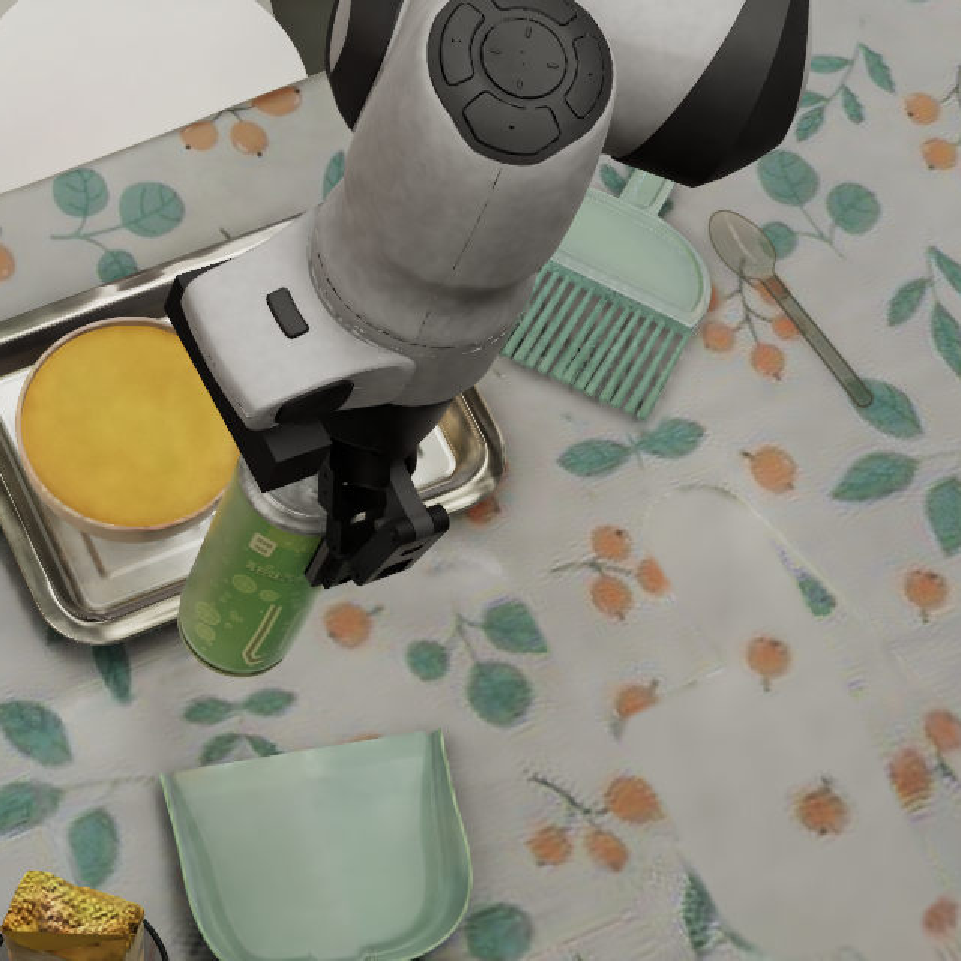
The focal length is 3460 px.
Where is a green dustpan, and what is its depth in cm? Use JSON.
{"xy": [268, 892], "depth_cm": 166.3}
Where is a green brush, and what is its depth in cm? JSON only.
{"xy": [647, 263], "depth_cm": 181.5}
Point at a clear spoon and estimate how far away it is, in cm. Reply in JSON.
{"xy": [729, 242], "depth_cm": 182.9}
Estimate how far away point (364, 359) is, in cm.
132.8
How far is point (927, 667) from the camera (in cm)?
173.5
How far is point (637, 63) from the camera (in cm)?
130.8
